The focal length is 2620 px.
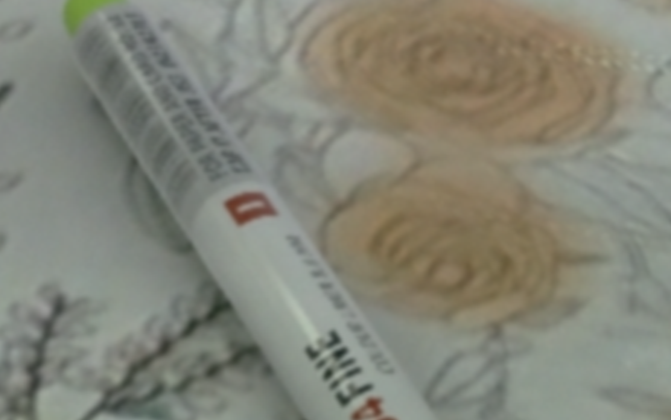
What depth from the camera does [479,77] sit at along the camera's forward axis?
320 mm

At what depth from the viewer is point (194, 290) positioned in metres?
0.273

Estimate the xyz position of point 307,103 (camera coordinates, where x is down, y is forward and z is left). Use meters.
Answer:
(-0.013, 0.309, 0.003)

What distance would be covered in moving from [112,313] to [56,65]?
5.1 centimetres

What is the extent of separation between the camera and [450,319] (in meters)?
0.275

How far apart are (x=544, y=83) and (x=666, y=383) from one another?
0.061m

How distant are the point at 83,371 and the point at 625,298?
0.061 metres

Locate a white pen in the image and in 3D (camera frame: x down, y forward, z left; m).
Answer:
[126,56], at (-0.017, 0.293, 0.023)

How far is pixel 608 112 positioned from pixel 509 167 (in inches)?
0.80

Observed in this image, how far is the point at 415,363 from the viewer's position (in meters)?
0.267

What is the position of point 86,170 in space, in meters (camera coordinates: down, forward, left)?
(-0.004, 0.290, 0.028)

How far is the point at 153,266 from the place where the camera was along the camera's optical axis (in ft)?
0.904

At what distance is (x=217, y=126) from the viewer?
281mm

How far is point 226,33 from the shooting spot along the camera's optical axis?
12.63 inches

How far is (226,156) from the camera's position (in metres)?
0.276
